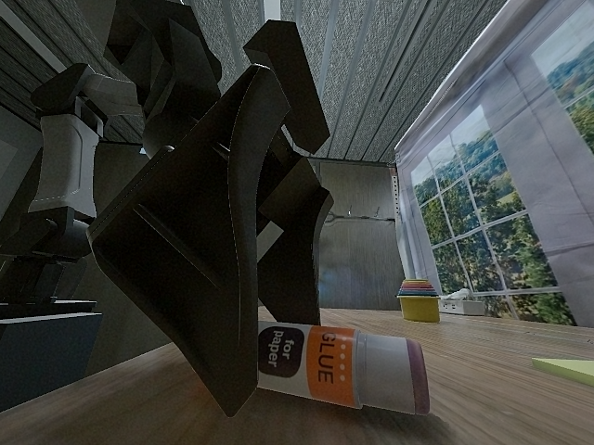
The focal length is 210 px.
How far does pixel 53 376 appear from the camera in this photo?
31.4 cm

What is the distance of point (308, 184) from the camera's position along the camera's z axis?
0.166m

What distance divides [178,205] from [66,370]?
0.444 metres

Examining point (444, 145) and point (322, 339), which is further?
point (444, 145)

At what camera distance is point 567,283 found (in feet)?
1.504

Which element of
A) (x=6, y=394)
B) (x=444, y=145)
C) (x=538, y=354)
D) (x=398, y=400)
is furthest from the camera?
(x=444, y=145)

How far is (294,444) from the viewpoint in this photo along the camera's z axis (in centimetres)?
6.2

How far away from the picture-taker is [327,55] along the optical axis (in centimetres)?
138.7

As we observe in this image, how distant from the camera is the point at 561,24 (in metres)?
0.491

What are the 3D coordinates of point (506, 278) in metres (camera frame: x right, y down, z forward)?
(0.614, 0.163, 0.591)

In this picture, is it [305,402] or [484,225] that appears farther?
[484,225]

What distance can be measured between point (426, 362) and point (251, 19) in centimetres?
172.5

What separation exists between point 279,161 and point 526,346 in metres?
0.314

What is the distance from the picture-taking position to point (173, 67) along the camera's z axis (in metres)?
0.157

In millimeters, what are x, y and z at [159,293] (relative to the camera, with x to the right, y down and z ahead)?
(-53, 27, 83)

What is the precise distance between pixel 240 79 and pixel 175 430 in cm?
12.5

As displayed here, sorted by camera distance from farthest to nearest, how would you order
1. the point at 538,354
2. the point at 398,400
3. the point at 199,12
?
the point at 199,12
the point at 538,354
the point at 398,400

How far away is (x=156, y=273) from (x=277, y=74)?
5.02 inches

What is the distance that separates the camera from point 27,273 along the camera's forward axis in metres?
0.320

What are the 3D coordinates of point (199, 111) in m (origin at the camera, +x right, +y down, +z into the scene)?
(-0.089, -0.103, 0.196)

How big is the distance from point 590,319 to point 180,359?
762 mm

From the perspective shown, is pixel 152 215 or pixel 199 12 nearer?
pixel 152 215

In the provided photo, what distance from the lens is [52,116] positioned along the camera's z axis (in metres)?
0.401
